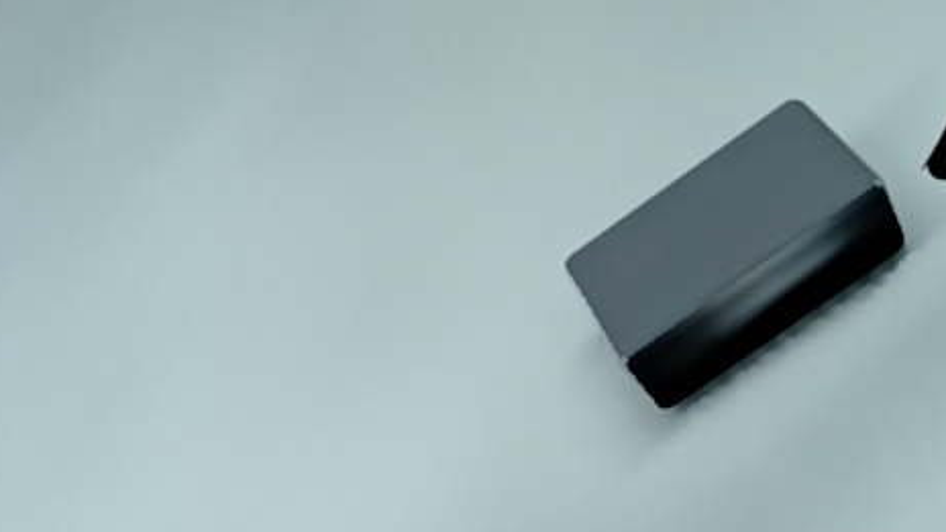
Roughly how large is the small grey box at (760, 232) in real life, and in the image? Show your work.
Real size ~ 9.8 cm
Opposite edges: (604, 340), (864, 161)
Size in pixels = sqrt((864 - 604)**2 + (340 - 161)**2) = 316 px
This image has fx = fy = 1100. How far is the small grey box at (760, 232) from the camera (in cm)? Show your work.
Depth = focal length * real size / size in pixels = 1100 * 9.8 / 316 = 34.1 cm
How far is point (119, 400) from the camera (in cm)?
51.9
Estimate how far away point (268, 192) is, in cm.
55.7
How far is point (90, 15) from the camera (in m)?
0.80
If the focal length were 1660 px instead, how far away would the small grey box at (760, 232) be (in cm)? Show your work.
Depth = focal length * real size / size in pixels = 1660 * 9.8 / 316 = 51.5 cm
